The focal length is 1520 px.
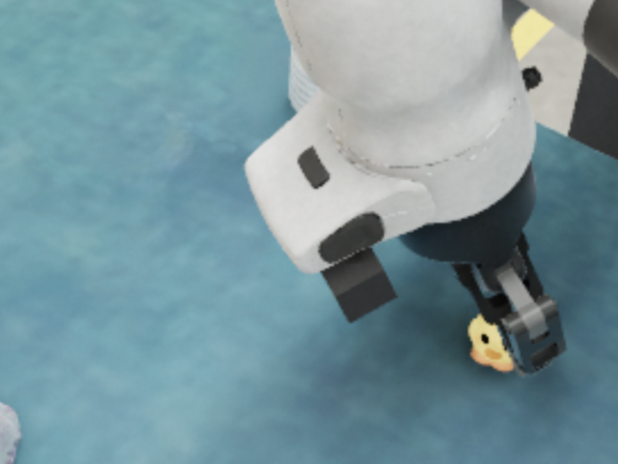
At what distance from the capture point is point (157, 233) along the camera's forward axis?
2.949 feet

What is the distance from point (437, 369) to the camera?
83.9 centimetres

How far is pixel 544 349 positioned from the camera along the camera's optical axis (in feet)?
2.487

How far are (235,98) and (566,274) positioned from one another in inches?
9.60

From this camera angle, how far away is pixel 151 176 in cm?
92.9

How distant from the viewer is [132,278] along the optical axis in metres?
0.875

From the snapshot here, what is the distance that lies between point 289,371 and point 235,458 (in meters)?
0.062

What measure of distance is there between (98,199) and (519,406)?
279mm

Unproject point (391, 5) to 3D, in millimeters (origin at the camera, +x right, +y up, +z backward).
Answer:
(31, 84, -561)

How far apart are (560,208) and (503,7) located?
0.998 feet

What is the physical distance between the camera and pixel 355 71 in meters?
0.590

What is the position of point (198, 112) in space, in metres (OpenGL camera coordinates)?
(-0.069, 0.075, -0.968)

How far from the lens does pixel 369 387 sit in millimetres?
829

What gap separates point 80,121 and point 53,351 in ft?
0.586

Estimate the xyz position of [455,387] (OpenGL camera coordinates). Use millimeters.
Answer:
(80, -85, -831)

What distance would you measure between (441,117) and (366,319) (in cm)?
26.0

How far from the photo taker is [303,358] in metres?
0.841

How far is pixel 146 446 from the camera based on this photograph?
0.800 m
